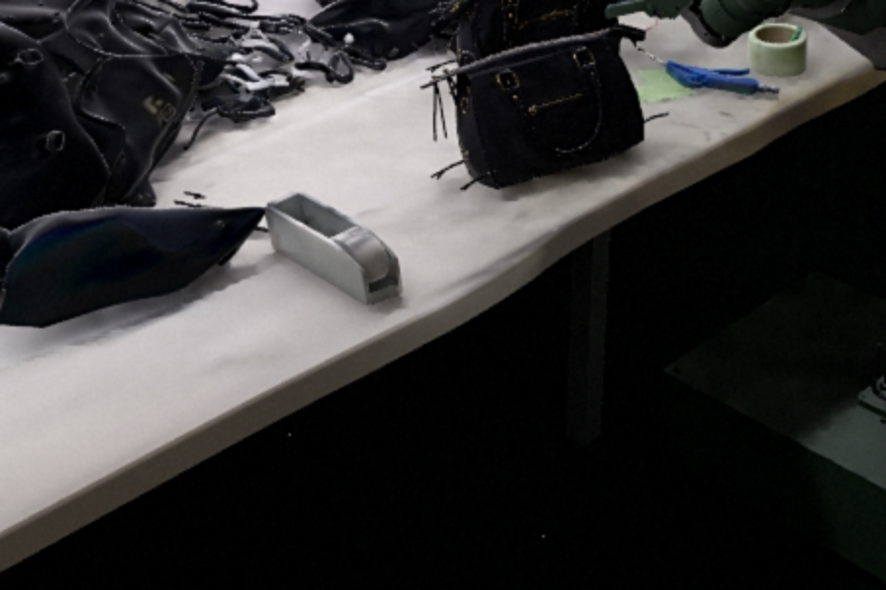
The straight-line distance between the pale green tape roll located at x=773, y=38 and the grey tape dispenser located at x=287, y=217 is 4 feet.
Looking at the grey tape dispenser located at x=287, y=217 and the pale green tape roll located at x=773, y=38, the camera sits closer to the grey tape dispenser.
